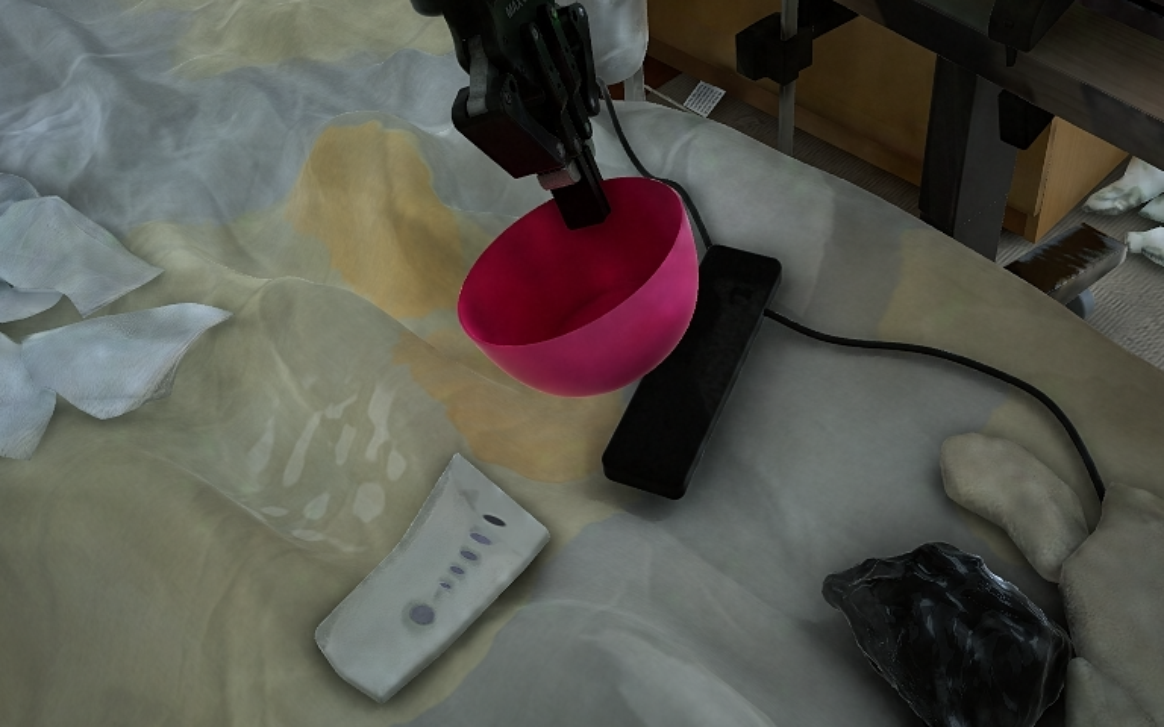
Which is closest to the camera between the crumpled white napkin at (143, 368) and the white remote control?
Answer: white remote control
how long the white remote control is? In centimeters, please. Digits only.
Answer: 11.9
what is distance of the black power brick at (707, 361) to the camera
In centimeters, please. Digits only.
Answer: 66.4
